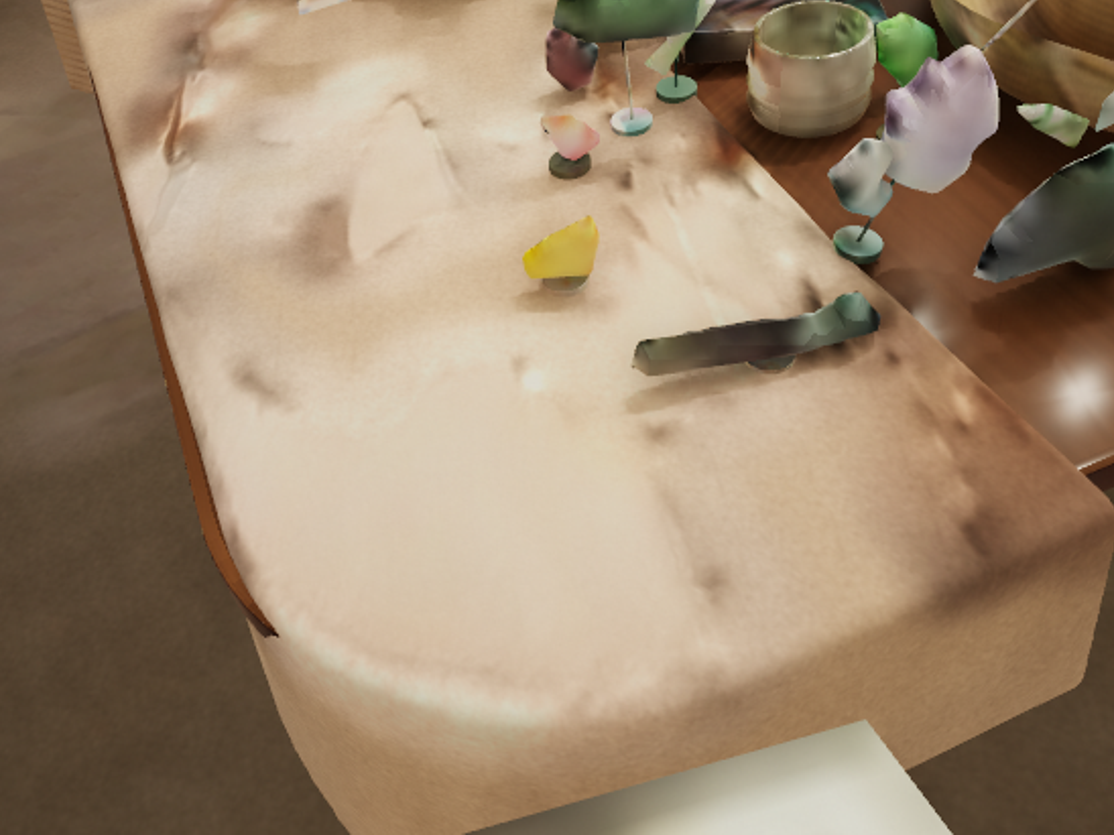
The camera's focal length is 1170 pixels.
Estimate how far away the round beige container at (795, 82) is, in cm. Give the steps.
True size ≈ 8.0 cm
Edge pixels: (811, 0), (811, 138)
Size in the image = 138 - 0 = 138 px
Distance = focal length * true size / size in the image = 1170 * 8.0 / 138 = 67.8 cm
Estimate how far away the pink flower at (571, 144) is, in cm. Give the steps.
True size ≈ 3.6 cm
Edge pixels: (569, 114), (574, 178)
Size in the image = sqrt((574 - 569)^2 + (178 - 114)^2) = 64 px
Distance = focal length * true size / size in the image = 1170 * 3.6 / 64 = 65.8 cm
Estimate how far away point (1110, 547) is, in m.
0.46
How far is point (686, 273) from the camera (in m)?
0.58
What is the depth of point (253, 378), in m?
0.57
